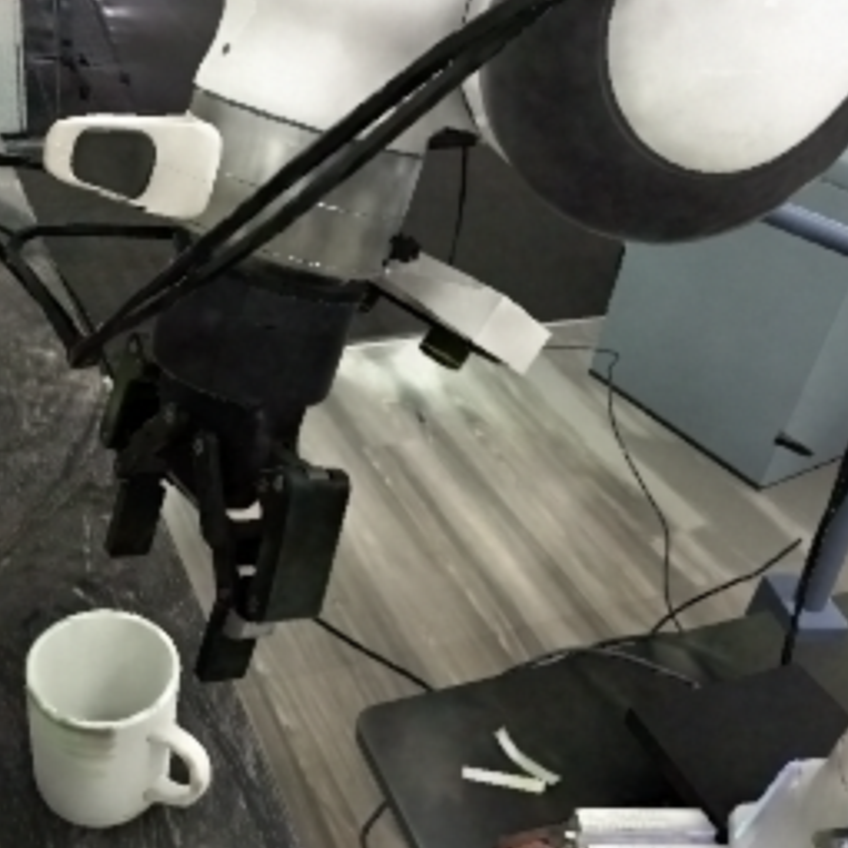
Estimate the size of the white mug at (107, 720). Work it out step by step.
Real size ≈ 11.3 cm
Edges: (77, 615), (135, 817)
Size in the image = √((135 − 77)² + (817 − 615)²) = 210 px
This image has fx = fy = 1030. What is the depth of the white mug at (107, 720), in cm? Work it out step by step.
Depth = focal length × real size / size in the image = 1030 × 11.3 / 210 = 55.4 cm
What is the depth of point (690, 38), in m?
0.245
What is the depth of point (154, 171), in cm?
36.2
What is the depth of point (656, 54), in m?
0.247
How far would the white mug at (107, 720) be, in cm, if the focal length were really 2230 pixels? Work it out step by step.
Depth = focal length × real size / size in the image = 2230 × 11.3 / 210 = 120.0 cm
